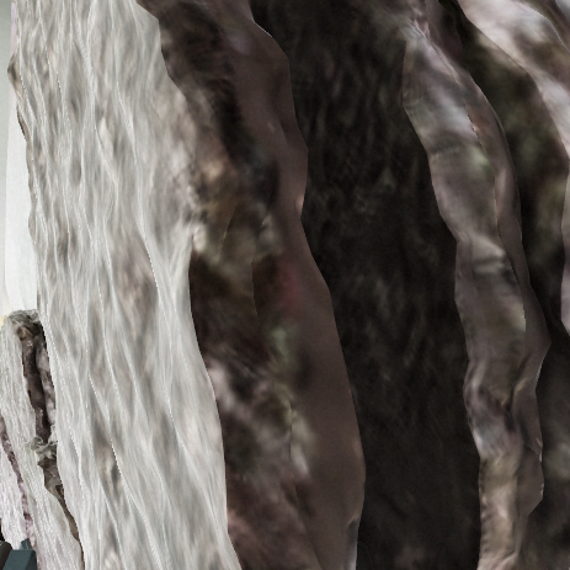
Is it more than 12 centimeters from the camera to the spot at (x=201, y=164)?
No

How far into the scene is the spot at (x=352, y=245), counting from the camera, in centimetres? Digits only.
10.4

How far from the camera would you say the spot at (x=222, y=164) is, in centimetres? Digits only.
7.0

